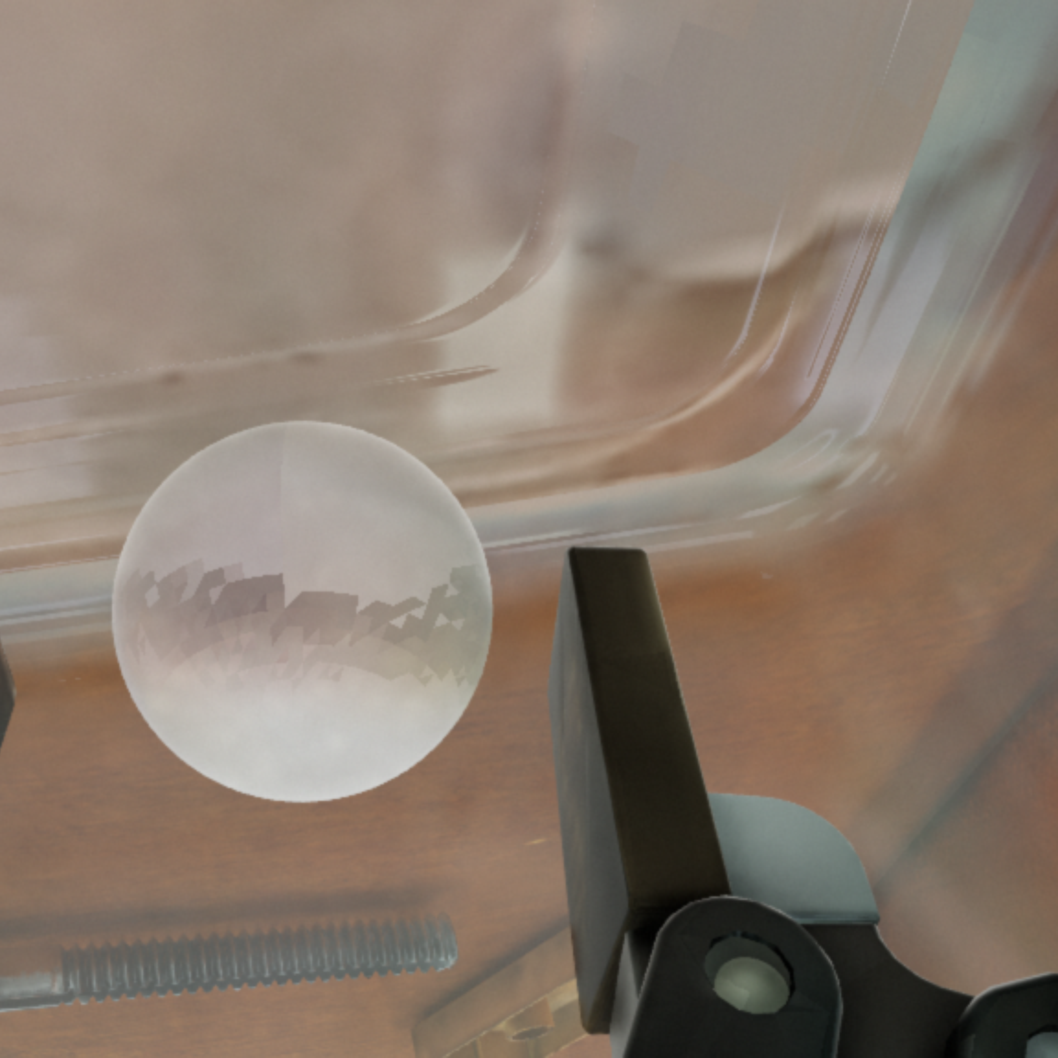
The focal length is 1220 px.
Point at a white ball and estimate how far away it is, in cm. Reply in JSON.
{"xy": [353, 656], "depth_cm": 10.0}
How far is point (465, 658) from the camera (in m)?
0.108
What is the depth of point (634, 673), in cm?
10.0
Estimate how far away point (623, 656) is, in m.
0.101
